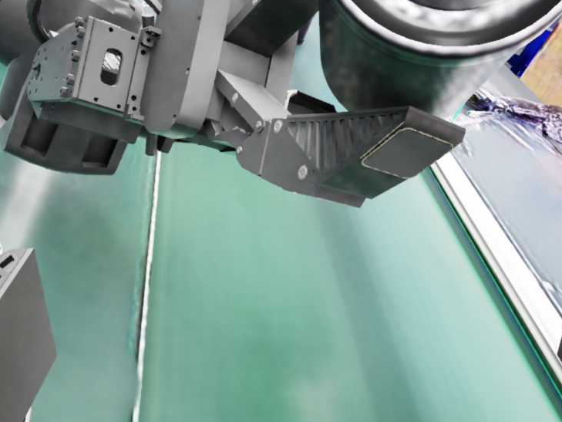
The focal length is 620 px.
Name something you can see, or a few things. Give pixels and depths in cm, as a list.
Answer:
- white rail (515, 285): 69.3 cm

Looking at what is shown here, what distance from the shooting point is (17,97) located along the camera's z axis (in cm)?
43.0

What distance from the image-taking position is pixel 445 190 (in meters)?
0.838

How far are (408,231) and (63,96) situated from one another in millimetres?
474

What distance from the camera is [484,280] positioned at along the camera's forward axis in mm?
685

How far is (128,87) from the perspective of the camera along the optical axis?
320 mm

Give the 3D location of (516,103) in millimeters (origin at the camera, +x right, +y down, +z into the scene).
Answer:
(519, -237, 1375)

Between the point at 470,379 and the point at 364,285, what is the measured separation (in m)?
0.122

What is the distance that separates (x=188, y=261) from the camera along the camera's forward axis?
49.8 centimetres

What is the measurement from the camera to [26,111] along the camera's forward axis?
0.398m

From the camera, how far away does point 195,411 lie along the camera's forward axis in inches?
15.14

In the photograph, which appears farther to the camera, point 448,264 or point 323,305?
point 448,264

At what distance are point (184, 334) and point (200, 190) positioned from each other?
18.9 centimetres

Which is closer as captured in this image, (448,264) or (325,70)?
(325,70)

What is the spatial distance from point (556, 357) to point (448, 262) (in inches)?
5.62

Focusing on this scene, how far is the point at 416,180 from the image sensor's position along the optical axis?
837mm

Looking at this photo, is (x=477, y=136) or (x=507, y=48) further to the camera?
(x=477, y=136)

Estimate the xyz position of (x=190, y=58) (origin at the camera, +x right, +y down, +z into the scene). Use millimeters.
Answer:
(-41, -69, 283)
